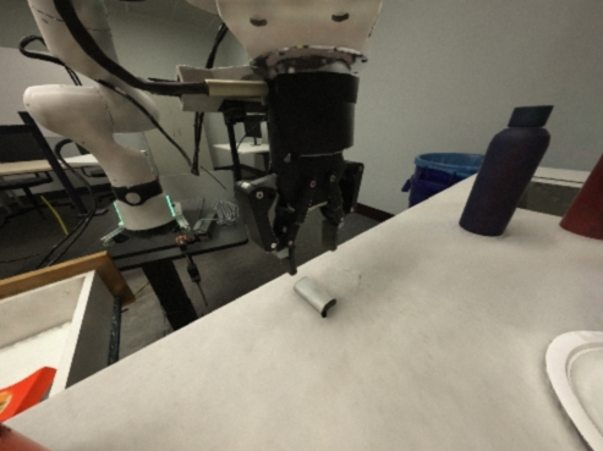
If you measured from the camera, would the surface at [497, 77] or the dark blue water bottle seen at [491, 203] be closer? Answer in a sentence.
Between the surface at [497, 77] and the dark blue water bottle seen at [491, 203], the one that comes first in depth is the dark blue water bottle seen at [491, 203].
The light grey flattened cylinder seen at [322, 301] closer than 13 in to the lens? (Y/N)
Y
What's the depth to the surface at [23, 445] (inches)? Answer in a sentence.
The depth at the surface at [23, 445] is 4.6 in.
